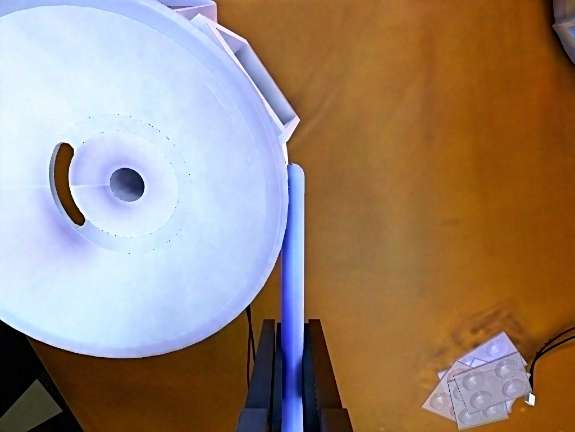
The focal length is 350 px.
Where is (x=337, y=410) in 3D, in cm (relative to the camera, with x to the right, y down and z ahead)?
(1.2, 4.6, 8.2)

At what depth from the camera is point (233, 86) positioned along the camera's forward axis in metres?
0.078

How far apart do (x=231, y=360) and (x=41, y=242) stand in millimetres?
135

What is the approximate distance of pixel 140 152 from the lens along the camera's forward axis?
10.0 cm

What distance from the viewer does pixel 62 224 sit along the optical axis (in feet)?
0.336

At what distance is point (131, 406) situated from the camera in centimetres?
21.3

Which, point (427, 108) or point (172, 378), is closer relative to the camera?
point (427, 108)

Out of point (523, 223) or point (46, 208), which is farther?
point (523, 223)

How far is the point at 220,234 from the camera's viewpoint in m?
0.098

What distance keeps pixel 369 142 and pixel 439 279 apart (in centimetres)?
8.6

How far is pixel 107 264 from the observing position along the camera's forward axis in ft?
0.344

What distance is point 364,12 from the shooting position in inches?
5.95

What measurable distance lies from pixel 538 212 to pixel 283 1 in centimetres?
16.2

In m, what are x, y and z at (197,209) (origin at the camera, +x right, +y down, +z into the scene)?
(-0.026, -0.002, 0.101)

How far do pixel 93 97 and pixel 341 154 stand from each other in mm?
110

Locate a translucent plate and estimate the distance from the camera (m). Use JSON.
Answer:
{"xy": [502, 372], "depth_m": 0.177}

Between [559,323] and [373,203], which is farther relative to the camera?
[559,323]

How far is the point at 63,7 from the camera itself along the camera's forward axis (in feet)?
0.242
